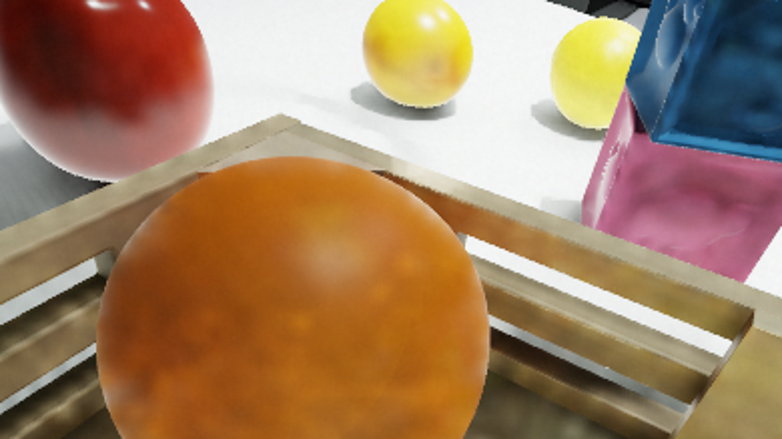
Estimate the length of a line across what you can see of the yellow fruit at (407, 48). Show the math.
Actual span: about 5.8 cm
Opposite edges: (360, 48), (472, 48)
Apparent span = 472 - 360 = 112 px
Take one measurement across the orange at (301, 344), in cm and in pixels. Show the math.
Actual span: about 6.3 cm
Opposite edges: (96, 344), (488, 344)
Apparent span = 488 - 96 = 392 px
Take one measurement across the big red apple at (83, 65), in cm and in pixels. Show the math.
Actual span: about 7.2 cm
Opposite edges: (0, 101), (194, 19)
Apparent span = sqrt((194 - 0)^2 + (101 - 19)^2) = 211 px
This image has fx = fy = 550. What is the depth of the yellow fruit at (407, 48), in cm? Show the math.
Depth = focal length * actual span / apparent span = 550 * 5.8 / 112 = 28.5 cm
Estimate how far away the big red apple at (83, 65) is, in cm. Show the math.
Depth = focal length * actual span / apparent span = 550 * 7.2 / 211 = 18.8 cm
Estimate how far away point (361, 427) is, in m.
0.080
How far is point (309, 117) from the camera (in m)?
0.287
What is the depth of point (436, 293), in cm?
8.6
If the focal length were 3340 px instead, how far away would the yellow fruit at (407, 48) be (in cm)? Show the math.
Depth = focal length * actual span / apparent span = 3340 * 5.8 / 112 = 173.0 cm
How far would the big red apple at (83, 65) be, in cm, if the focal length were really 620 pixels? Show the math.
Depth = focal length * actual span / apparent span = 620 * 7.2 / 211 = 21.2 cm
